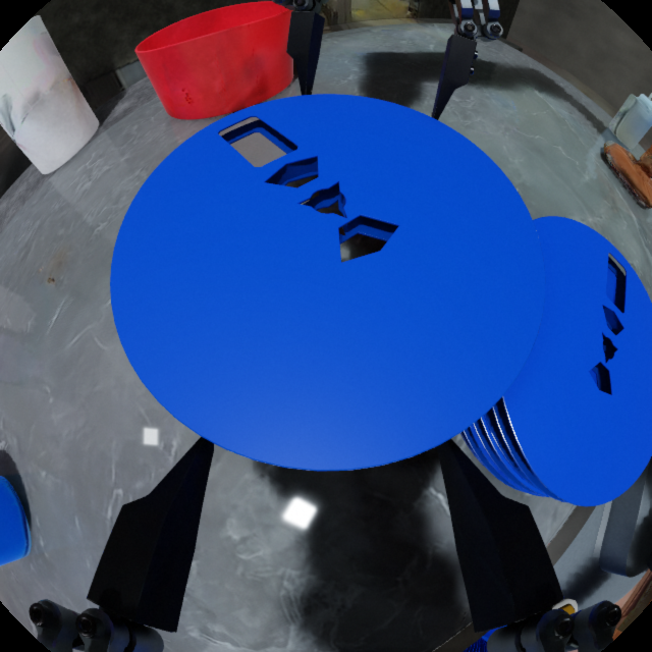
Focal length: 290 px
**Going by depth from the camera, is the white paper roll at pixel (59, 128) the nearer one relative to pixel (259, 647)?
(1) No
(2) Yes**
(1)

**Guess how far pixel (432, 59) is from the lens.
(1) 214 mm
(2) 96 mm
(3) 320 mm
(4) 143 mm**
(3)

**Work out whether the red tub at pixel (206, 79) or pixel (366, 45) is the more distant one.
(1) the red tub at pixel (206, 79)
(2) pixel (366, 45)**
(2)

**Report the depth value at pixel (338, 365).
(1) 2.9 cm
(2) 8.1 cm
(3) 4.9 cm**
(2)

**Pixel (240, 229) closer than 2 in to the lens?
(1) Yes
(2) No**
(2)

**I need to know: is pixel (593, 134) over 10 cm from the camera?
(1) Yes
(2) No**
(1)

